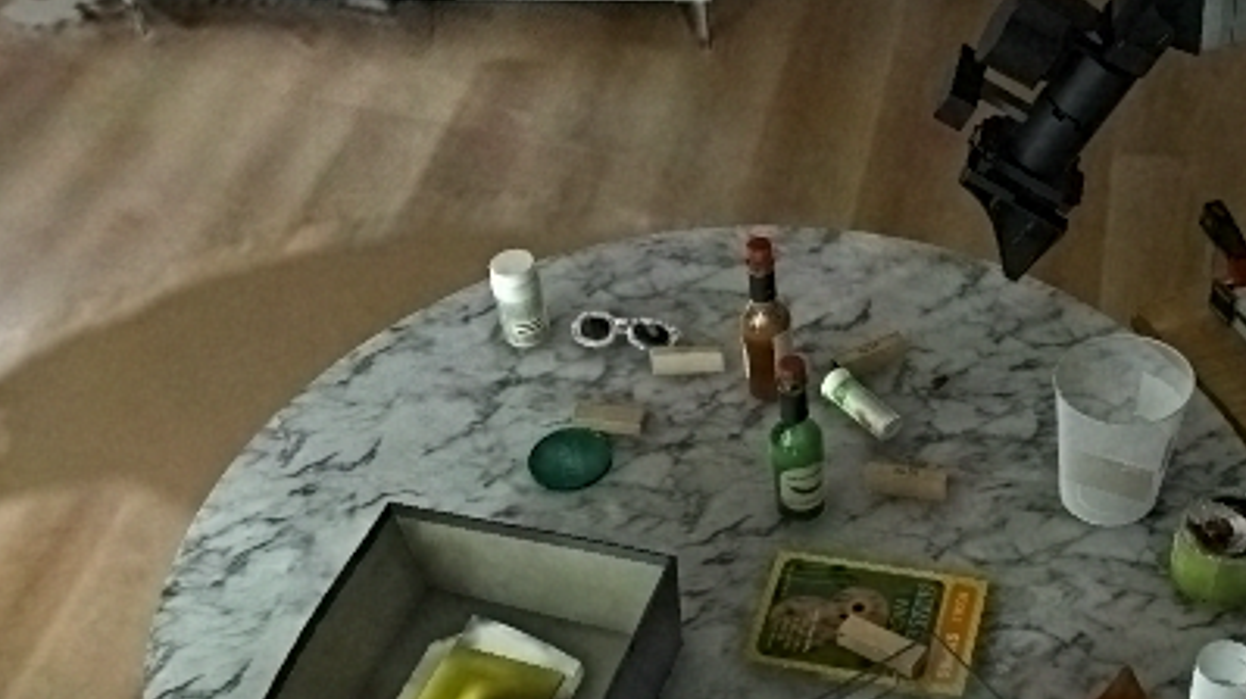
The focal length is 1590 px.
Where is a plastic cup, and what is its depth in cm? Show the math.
Location: (1122, 388)
Opposite edges: (1076, 514), (1140, 337)
Size in pixels = sqrt((1140 - 1076)^2 + (514 - 337)^2) = 188 px
Real size: about 16.3 cm
Distance = focal length * real size / size in pixels = 1590 * 16.3 / 188 = 137.9 cm
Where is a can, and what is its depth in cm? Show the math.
Location: (1194, 569)
Opposite edges: (1212, 605), (1240, 490)
Size in pixels = sqrt((1240 - 1212)^2 + (605 - 490)^2) = 118 px
Real size: about 10.2 cm
Distance = focal length * real size / size in pixels = 1590 * 10.2 / 118 = 137.4 cm
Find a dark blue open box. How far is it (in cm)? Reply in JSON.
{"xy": [591, 616], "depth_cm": 142.1}
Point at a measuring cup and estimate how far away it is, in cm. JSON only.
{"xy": [1225, 688], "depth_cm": 123.9}
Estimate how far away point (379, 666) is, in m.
1.44
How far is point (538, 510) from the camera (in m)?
1.54
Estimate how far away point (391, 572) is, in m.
1.43
